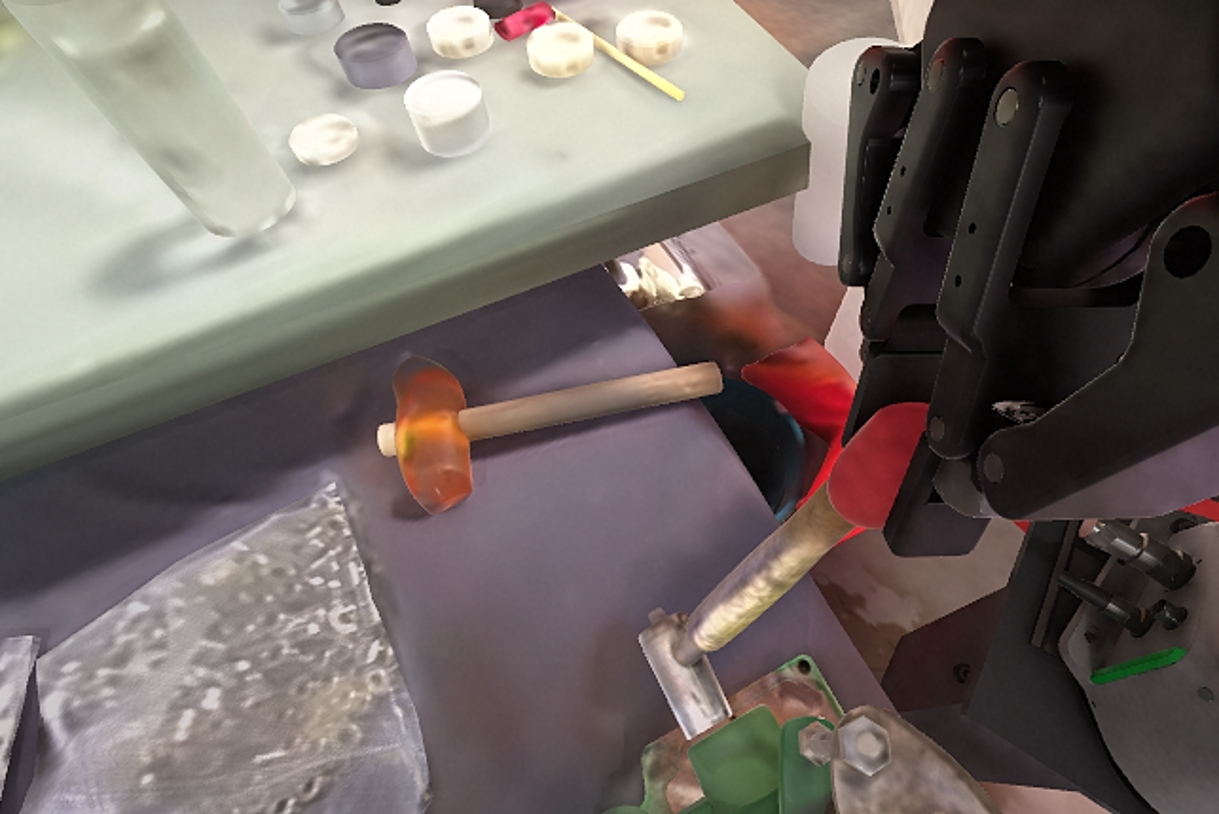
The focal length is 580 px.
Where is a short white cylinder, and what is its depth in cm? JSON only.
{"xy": [459, 99], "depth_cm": 44.4}
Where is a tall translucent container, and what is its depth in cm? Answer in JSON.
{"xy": [177, 126], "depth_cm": 35.9}
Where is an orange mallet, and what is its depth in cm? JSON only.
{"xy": [423, 441], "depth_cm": 47.4}
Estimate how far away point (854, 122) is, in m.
0.15
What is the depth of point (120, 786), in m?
0.38
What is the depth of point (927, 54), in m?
0.12
